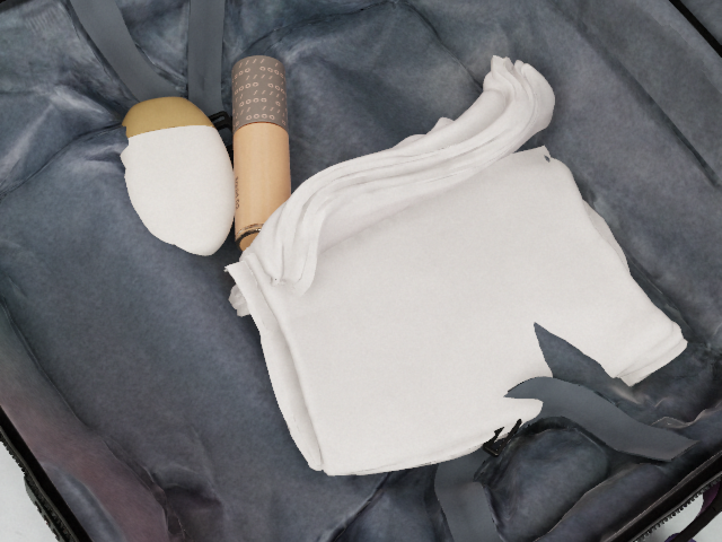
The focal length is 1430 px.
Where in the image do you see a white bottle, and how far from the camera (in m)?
(188,202), 0.773 m

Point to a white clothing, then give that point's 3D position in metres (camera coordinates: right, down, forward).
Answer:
[407,277], at (0.025, 0.003, 0.761)

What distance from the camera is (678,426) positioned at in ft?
2.306

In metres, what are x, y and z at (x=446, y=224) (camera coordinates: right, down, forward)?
(0.047, -0.026, 0.790)

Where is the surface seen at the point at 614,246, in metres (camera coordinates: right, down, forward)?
(0.143, -0.014, 0.813)

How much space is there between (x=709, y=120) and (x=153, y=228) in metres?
0.300

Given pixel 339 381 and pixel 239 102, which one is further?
pixel 239 102

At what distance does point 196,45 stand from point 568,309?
0.848 ft

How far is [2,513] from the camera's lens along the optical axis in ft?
2.366

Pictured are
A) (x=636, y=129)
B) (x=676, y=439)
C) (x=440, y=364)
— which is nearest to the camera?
(x=676, y=439)

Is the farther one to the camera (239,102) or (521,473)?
(239,102)

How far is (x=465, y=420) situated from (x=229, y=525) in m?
0.129

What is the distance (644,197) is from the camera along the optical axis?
2.661 feet

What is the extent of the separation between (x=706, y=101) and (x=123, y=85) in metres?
0.319

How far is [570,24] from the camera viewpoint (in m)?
0.816

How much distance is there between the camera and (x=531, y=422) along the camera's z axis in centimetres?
73.8

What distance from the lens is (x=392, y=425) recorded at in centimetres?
71.0

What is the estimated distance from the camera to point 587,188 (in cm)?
83.2

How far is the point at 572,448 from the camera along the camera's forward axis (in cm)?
71.5
